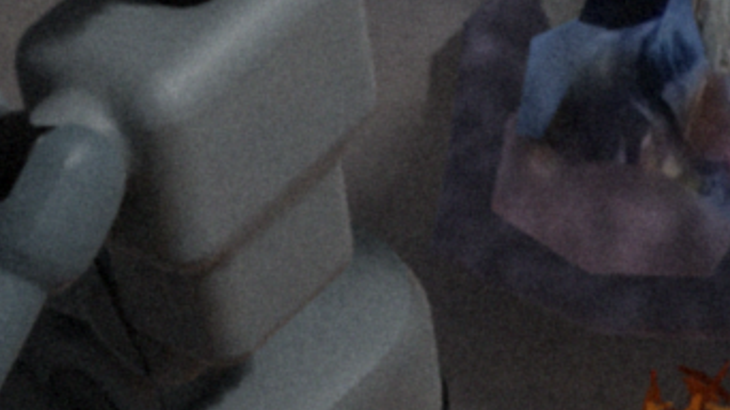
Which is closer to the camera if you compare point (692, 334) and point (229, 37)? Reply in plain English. Between point (692, 334) and point (229, 37), the one more in the foreground is point (229, 37).
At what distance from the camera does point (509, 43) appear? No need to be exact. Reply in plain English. Point (509, 43) sits 16 feet from the camera.
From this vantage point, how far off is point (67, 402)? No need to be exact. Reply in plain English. From the viewpoint of this photo, point (67, 402) is 14 feet away.
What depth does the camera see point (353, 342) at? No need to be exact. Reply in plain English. Point (353, 342) lies at roughly 14 feet from the camera.
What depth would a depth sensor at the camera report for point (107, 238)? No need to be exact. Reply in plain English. The depth of point (107, 238) is 12 feet.
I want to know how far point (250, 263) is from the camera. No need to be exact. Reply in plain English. The estimated depth of point (250, 263) from the camera is 13 feet.
